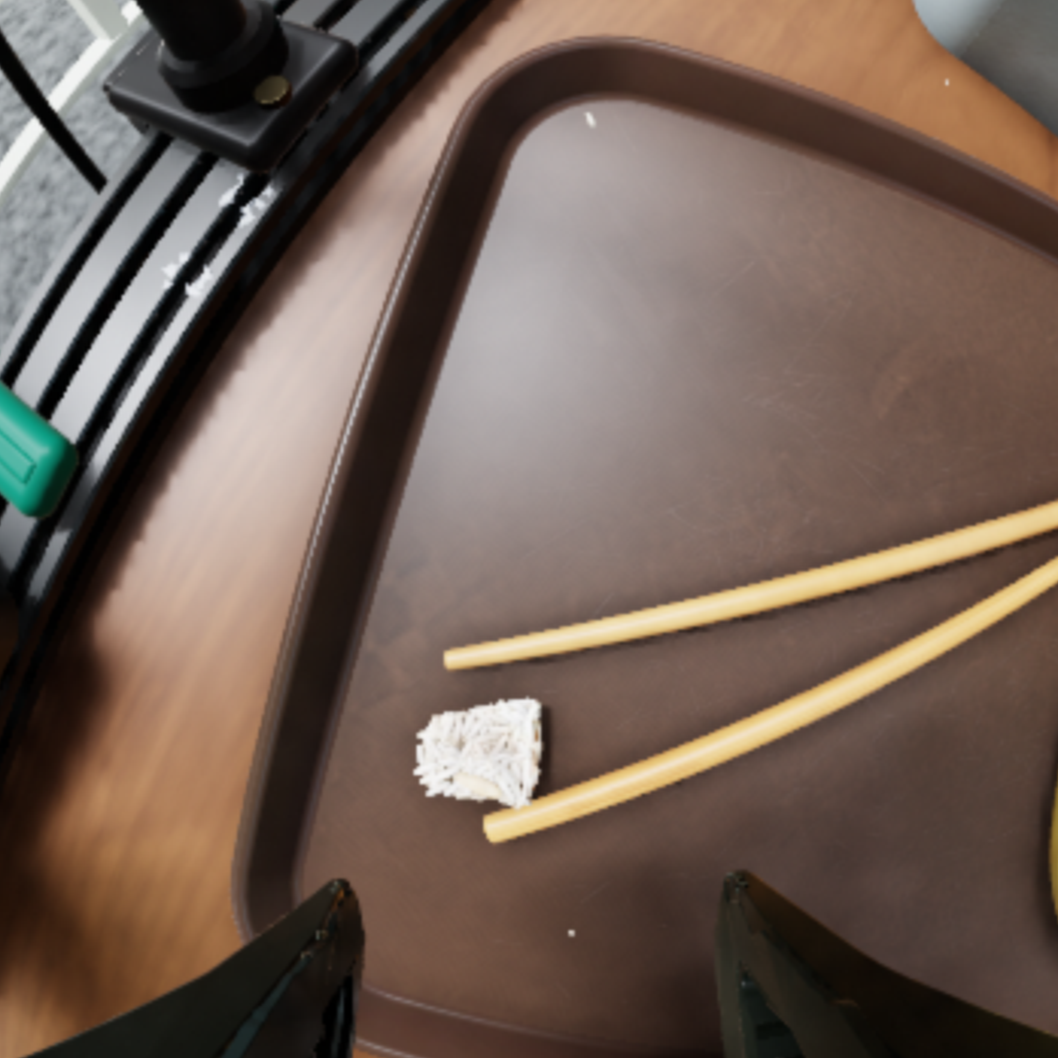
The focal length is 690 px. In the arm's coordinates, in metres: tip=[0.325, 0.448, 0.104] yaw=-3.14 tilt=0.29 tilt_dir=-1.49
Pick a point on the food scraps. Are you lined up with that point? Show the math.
Food scraps: at (506, 770)
Where the gripper would land: (532, 775)
Offset right in the image ~ -0.006 m
Offset up in the image ~ 0.002 m
Image right, in the arm's axes = (cos(yaw), sin(yaw)) = (cos(-3.14), sin(-3.14)) = (-1.000, -0.002)
Image up, in the arm's axes = (-sin(yaw), cos(yaw)) = (0.002, -1.000)
Move = offset right * image right + offset up * image up = -0.006 * (-1.000, -0.002) + 0.002 * (0.002, -1.000) = (0.006, -0.002) m
New position = tip + move = (0.325, 0.448) + (0.006, -0.002) = (0.331, 0.446) m
Length of the move = sqrt(0.006**2 + (-0.002)**2) = 0.006 m
Lined up (within 0.02 m)? 0.006 < 0.02, so yes
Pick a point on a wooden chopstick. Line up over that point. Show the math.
Wooden chopstick: at (761, 594)
Where the gripper would land: (532, 775)
Offset right in the image ~ 0.056 m
Offset up in the image ~ 0.043 m
Image right, in the arm's axes = (cos(yaw), sin(yaw)) = (cos(-3.14), sin(-3.14)) = (-1.000, -0.002)
Image up, in the arm's axes = (-sin(yaw), cos(yaw)) = (0.002, -1.000)
Move = offset right * image right + offset up * image up = 0.056 * (-1.000, -0.002) + 0.043 * (0.002, -1.000) = (-0.056, -0.043) m
New position = tip + move = (0.325, 0.448) + (-0.056, -0.043) = (0.269, 0.405) m
Length of the move = sqrt((-0.056)**2 + (-0.043)**2) = 0.071 m
Lined up before the move (within 0.02 m)? 0.071 >= 0.02, so no
